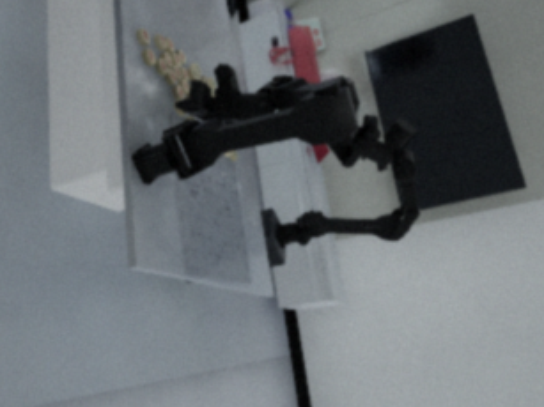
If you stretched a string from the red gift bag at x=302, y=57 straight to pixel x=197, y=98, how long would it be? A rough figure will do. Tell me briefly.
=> Between the red gift bag at x=302, y=57 and pixel x=197, y=98, the distance is 207 cm.
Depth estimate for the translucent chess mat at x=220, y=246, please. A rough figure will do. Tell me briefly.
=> The translucent chess mat at x=220, y=246 lies at roughly 107 cm from the camera.
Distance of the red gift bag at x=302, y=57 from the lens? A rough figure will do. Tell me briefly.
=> The camera sees the red gift bag at x=302, y=57 at a depth of 280 cm.
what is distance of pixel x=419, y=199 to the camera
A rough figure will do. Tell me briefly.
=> From where the picture was taken, pixel x=419, y=199 is about 250 cm away.
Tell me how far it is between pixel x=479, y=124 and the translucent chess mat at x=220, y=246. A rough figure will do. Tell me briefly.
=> Pixel x=479, y=124 and the translucent chess mat at x=220, y=246 are 191 cm apart.
